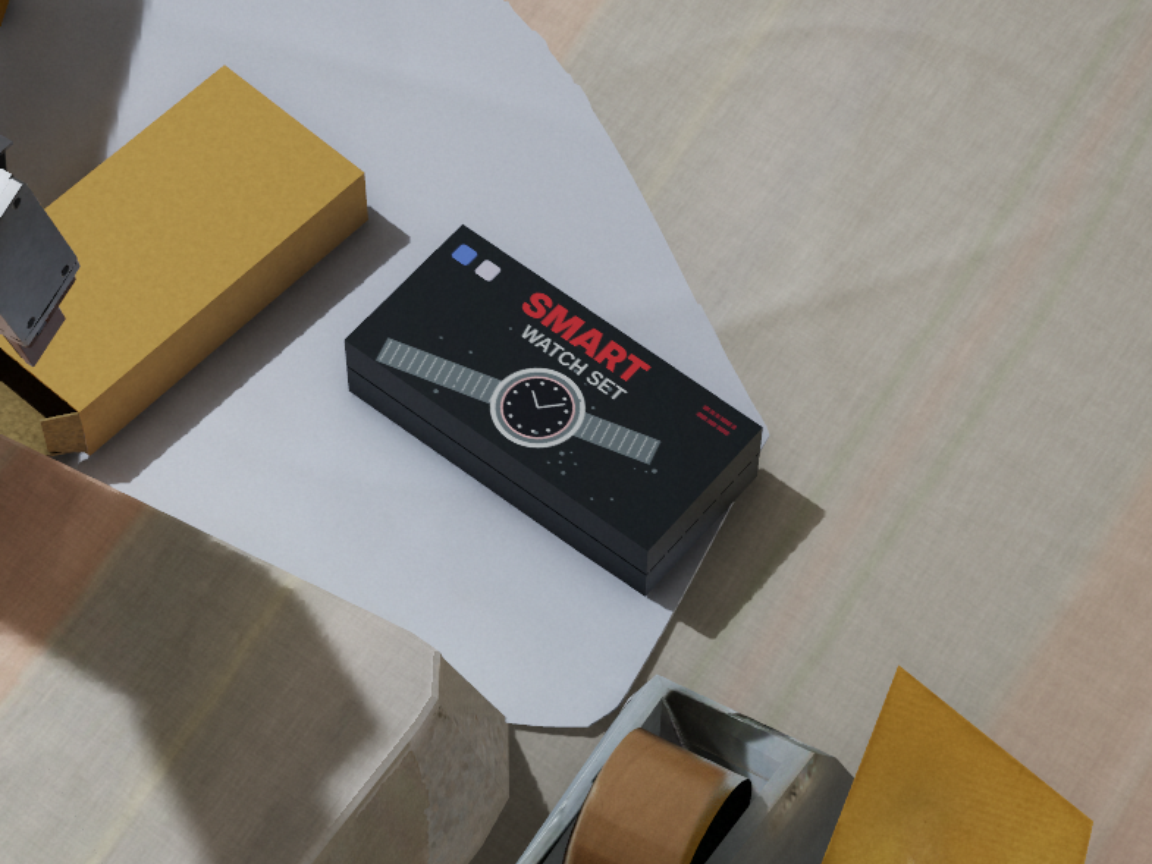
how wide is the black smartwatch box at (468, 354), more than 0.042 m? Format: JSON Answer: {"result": true}
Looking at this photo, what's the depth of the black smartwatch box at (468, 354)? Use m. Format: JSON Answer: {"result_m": 1.6}
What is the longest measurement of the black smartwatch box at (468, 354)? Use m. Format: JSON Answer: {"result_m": 0.2}
